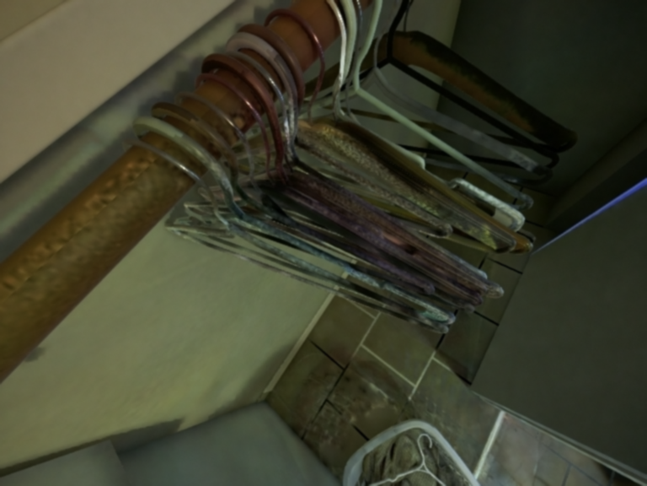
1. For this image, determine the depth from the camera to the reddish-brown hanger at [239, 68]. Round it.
13 cm
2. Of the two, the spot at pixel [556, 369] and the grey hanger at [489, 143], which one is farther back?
the spot at pixel [556, 369]
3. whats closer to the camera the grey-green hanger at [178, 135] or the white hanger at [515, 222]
the grey-green hanger
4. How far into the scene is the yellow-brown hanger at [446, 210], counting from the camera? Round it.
23 cm
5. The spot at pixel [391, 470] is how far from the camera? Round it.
86 cm
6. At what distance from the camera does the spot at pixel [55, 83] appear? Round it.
7 cm
